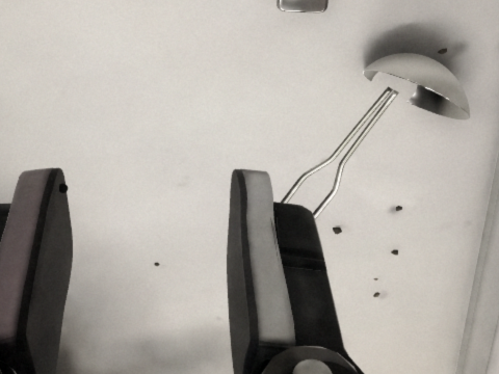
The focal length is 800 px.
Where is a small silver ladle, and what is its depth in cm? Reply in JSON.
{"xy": [448, 98], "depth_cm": 24.8}
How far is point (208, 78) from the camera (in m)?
0.279
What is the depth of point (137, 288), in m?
0.345
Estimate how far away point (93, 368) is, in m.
0.379
